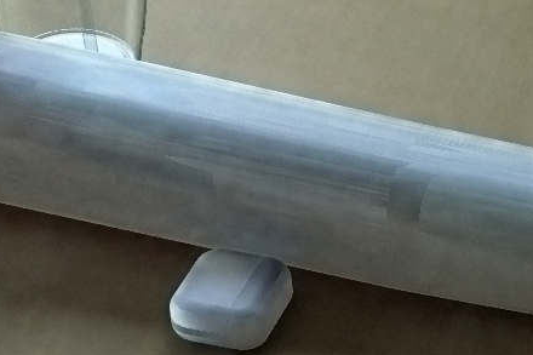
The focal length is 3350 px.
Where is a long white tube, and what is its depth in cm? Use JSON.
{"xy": [399, 204], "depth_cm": 146.2}
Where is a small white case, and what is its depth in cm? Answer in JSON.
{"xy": [222, 310], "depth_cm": 145.9}
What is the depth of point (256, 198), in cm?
148.5
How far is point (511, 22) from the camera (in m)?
1.678
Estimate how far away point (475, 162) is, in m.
1.470
